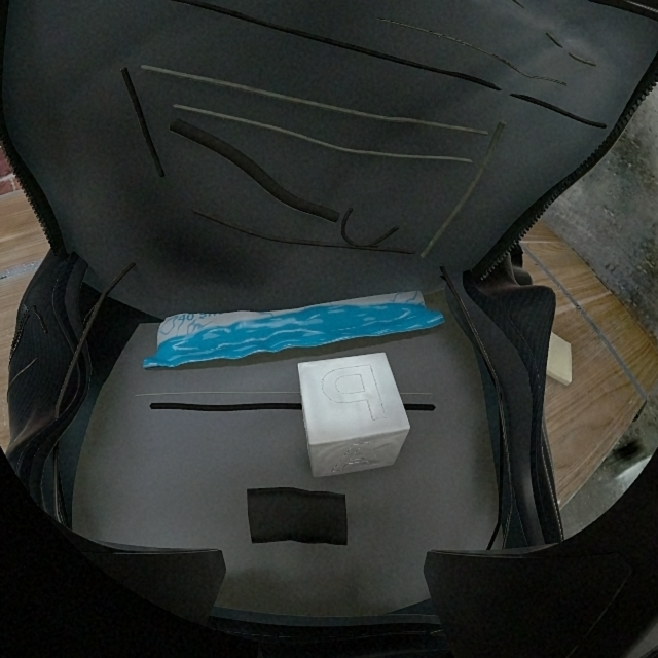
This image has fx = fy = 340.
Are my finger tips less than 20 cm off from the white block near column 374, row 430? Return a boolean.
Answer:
True
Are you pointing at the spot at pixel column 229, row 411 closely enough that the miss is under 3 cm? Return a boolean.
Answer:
False
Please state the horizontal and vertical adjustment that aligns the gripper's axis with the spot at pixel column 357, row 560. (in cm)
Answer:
1.8 cm to the right; 5.7 cm down.
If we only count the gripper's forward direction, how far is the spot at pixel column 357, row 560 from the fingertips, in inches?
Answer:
2.2 in.
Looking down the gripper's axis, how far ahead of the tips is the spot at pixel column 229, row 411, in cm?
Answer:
11.5 cm.
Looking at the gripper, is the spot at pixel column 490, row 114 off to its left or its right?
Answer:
Right.
